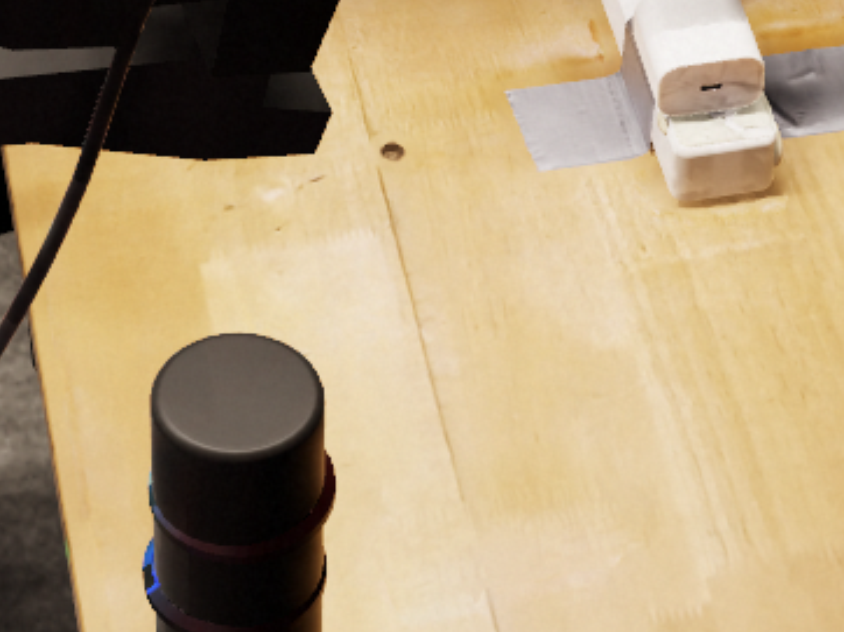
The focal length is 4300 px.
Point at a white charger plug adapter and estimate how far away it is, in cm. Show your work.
Pixel: (709, 57)
Endpoints: (643, 66), (753, 30)
Span in the image = √((753 - 643)² + (66 - 30)²) = 116 px
Real span ≈ 4.5 cm
Distance = focal length × real span / span in the image = 4300 × 4.5 / 116 = 166.8 cm
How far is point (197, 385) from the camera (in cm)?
105.2
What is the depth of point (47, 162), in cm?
169.8
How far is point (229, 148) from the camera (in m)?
1.144
